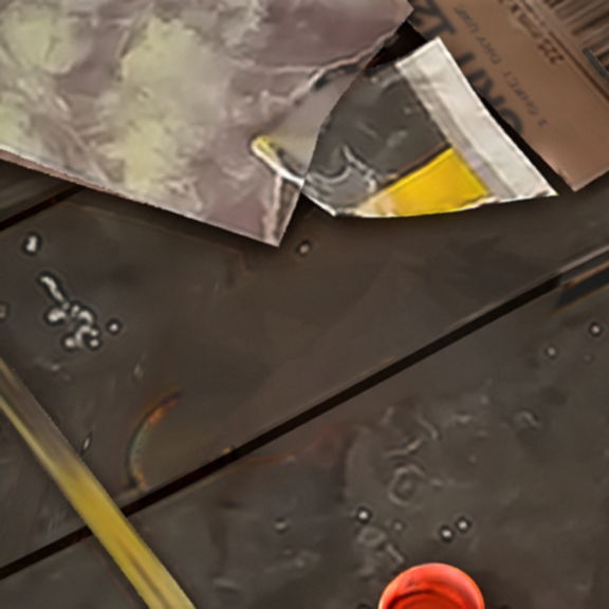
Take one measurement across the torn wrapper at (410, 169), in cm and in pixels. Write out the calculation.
Physical size ≈ 5.7 cm
Edges: (349, 216), (488, 111)
Size in the image = √((488 - 349)² + (216 - 111)²) = 174 px
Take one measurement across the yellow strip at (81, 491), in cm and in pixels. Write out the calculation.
Physical size ≈ 1.1 cm
Edges: (68, 502), (97, 480)
Size in the image = √((97 - 68)² + (502 - 480)²) = 36 px
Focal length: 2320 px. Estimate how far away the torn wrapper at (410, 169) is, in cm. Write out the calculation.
Distance = focal length × physical size / size in the image = 2320 × 5.7 / 174 = 76.0 cm
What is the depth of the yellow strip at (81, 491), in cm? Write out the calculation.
Distance = focal length × physical size / size in the image = 2320 × 1.1 / 36 = 70.9 cm
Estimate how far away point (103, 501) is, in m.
0.69
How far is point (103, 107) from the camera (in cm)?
73.8
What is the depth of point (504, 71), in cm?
75.1
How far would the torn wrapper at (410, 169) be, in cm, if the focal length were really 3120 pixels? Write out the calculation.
Distance = focal length × physical size / size in the image = 3120 × 5.7 / 174 = 102.2 cm
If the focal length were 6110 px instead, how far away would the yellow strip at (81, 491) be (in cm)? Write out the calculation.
Distance = focal length × physical size / size in the image = 6110 × 1.1 / 36 = 186.7 cm
